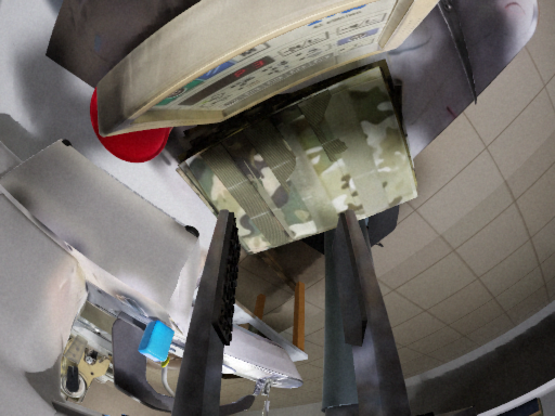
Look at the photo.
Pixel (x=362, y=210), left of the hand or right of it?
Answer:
right
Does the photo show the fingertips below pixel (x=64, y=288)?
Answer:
no
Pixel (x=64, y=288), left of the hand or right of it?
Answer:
left
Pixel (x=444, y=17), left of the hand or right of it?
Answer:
right
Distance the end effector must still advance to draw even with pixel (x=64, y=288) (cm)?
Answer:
0.7 centimeters
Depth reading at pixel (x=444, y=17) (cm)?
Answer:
14.8 centimeters
